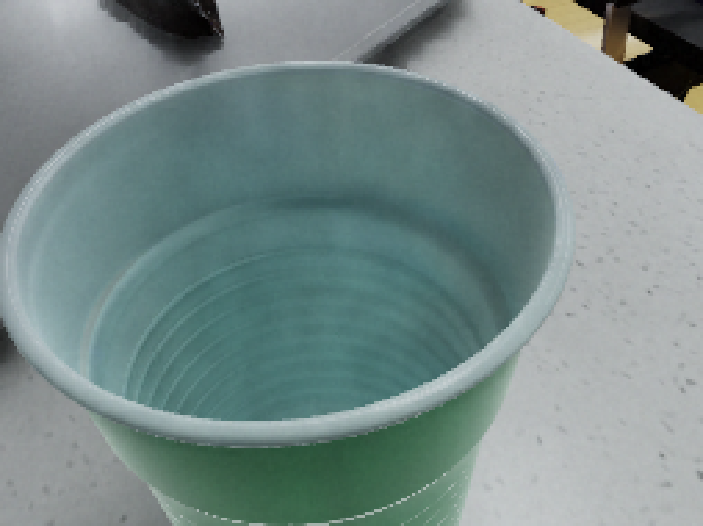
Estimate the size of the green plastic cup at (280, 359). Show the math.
Actual span ≈ 8.3 cm
Edges: (135, 474), (547, 151)
Span in pixels = √((547 - 135)² + (474 - 151)²) = 524 px
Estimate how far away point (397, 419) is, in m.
0.090
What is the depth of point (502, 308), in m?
0.144
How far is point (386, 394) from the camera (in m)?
0.198
